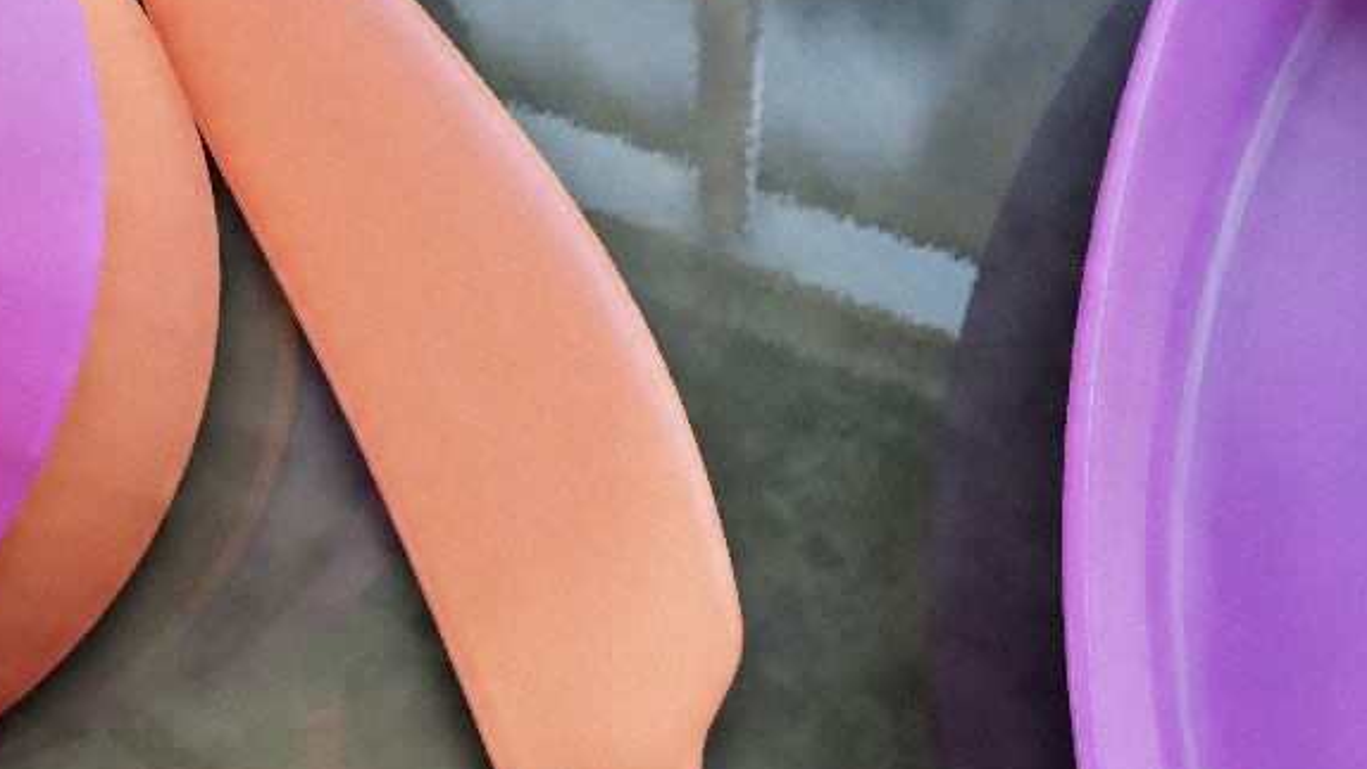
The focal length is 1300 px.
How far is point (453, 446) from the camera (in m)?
0.089
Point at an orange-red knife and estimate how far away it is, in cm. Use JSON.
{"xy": [277, 53], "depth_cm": 9.2}
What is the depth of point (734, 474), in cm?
9.3
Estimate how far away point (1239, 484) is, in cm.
9.0
